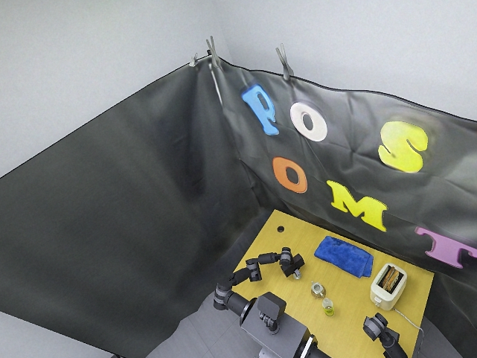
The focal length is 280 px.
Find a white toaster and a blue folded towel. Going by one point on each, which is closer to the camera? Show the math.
White toaster: pixel (379, 297), depth ≈ 163.3 cm
Blue folded towel: pixel (351, 263), depth ≈ 193.1 cm
Depths: 163.3 < 193.1
Answer: white toaster
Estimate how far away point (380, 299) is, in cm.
163.8
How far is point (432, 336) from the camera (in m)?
2.137
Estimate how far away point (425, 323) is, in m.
2.206
